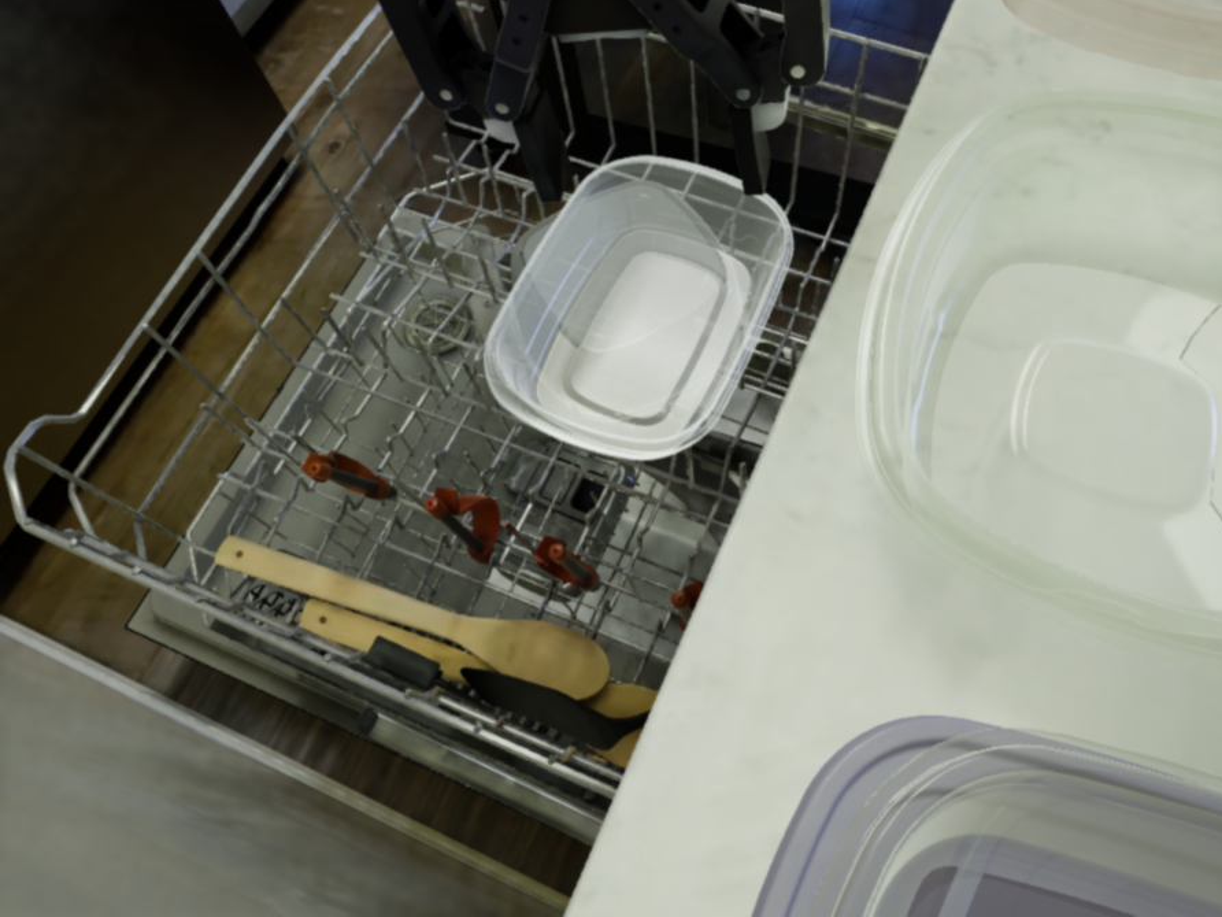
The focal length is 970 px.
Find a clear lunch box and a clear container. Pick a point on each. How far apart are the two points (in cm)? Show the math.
Clear lunch box: at (665, 337), depth ≈ 65.9 cm
Clear container: at (1013, 413), depth ≈ 32.5 cm
Difference across the image ≈ 13.7 cm
Depth difference = 65.9 − 32.5 = 33.4 cm
Total distance = √(difference across the image² + depth difference²) = √(13.7² + 33.4²) = 36.1 cm
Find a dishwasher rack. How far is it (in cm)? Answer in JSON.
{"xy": [384, 665], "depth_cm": 53.3}
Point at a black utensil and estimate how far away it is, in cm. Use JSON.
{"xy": [573, 718], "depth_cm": 60.6}
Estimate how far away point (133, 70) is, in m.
1.147
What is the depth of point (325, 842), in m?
0.772
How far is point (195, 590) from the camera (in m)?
0.561
